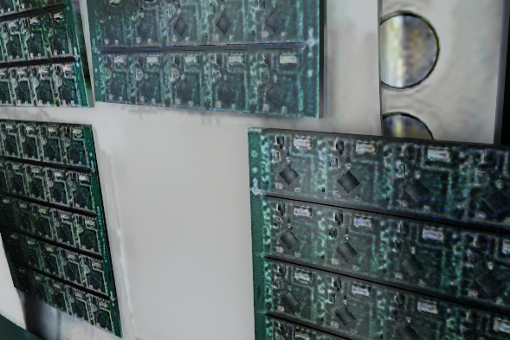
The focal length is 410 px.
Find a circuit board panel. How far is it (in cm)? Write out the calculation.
Position in the image: (65, 272)
Edges: (34, 120), (62, 311)
Apparent size = sqrt((62 - 34)^2 + (311 - 120)^2) = 193 px
Physical size ≈ 11.6 cm
Depth = focal length * physical size / apparent size = 410 * 11.6 / 193 = 24.6 cm
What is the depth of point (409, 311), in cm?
12.6
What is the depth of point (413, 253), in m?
0.121
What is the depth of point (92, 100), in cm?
19.1
